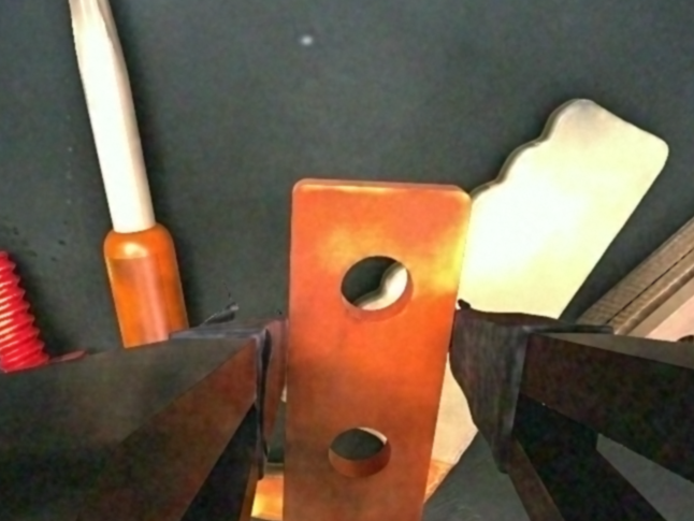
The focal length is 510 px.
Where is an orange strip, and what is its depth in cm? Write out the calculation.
Pixel: (322, 498)
Edge pixels: (286, 377), (442, 384)
Size in pixels = √((442 - 286)² + (384 - 377)²) = 156 px
Real size ≈ 3.0 cm
Depth = focal length × real size / size in pixels = 510 × 3.0 / 156 = 9.8 cm
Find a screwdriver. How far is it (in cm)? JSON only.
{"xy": [154, 316], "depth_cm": 14.5}
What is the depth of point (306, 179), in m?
0.086
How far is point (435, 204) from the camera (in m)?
0.085
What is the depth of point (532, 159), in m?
0.145
